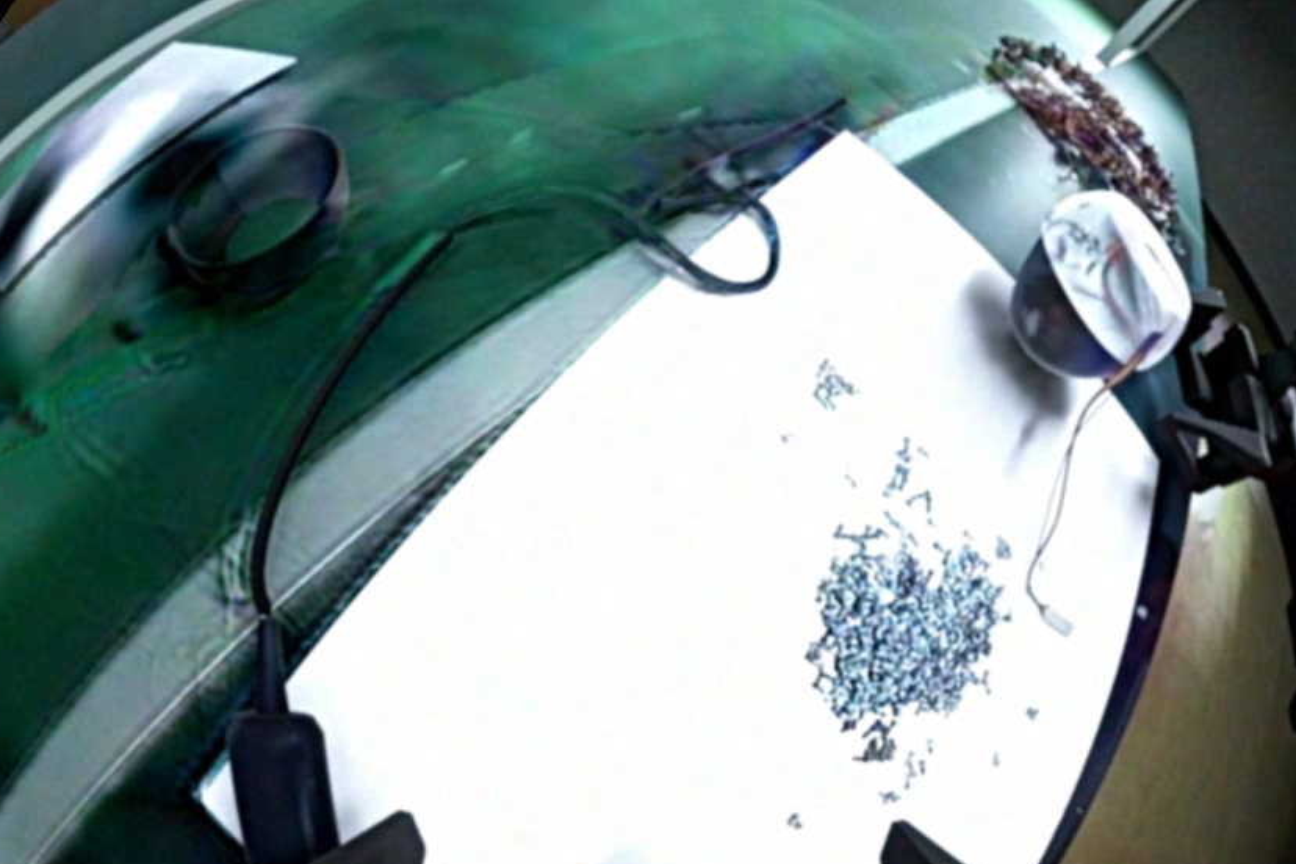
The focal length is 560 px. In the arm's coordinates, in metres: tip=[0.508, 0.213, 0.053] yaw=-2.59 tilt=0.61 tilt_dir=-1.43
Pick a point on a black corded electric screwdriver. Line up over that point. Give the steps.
Black corded electric screwdriver: at (299, 835)
Where the gripper would land: (592, 767)
Offset right in the picture ≈ -0.094 m
Offset up in the picture ≈ -0.023 m
Picture right, in the arm's axes = (cos(yaw), sin(yaw)) = (cos(-2.59), sin(-2.59)) = (-0.852, -0.524)
Picture up, in the arm's axes = (-sin(yaw), cos(yaw)) = (0.524, -0.852)
Move = offset right × picture right + offset up × picture up = -0.094 × (-0.852, -0.524) + (-0.023) × (0.524, -0.852) = (0.068, 0.069) m
Target = tip + move = (0.508, 0.213) + (0.068, 0.069) = (0.576, 0.282) m
Distance to move = √(0.068² + 0.069²) = 0.097 m
Lined up before moving (within 0.02 m)? 0.097 ≥ 0.02, so no
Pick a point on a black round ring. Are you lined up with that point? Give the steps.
Black round ring: at (295, 154)
Where the gripper would land: (592, 767)
Offset right in the picture ≈ -0.166 m
Offset up in the picture ≈ 0.253 m
Picture right, in the arm's axes = (cos(yaw), sin(yaw)) = (cos(-2.59), sin(-2.59)) = (-0.852, -0.524)
Picture up, in the arm's axes = (-sin(yaw), cos(yaw)) = (0.524, -0.852)
Move = offset right × picture right + offset up × picture up = -0.166 × (-0.852, -0.524) + 0.253 × (0.524, -0.852) = (0.274, -0.129) m
Target = tip + move = (0.508, 0.213) + (0.274, -0.129) = (0.782, 0.084) m
Distance to move = √(0.274² + (-0.129)²) = 0.303 m
Lined up (within 0.02 m)? 0.303 ≥ 0.02, so no
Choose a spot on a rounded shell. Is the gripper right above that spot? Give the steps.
Rounded shell: at (1115, 307)
Where the gripper would land: (592, 767)
Offset right in the picture ≈ 0.235 m
Offset up in the picture ≈ 0.188 m
Picture right, in the arm's axes = (cos(yaw), sin(yaw)) = (cos(-2.59), sin(-2.59)) = (-0.852, -0.524)
Picture up, in the arm's axes = (-sin(yaw), cos(yaw)) = (0.524, -0.852)
Move = offset right × picture right + offset up × picture up = 0.235 × (-0.852, -0.524) + 0.188 × (0.524, -0.852) = (-0.102, -0.283) m
Target = tip + move = (0.508, 0.213) + (-0.102, -0.283) = (0.406, -0.070) m
Distance to move = √((-0.102)² + (-0.283)²) = 0.301 m
Lined up (within 0.02 m)? 0.301 ≥ 0.02, so no
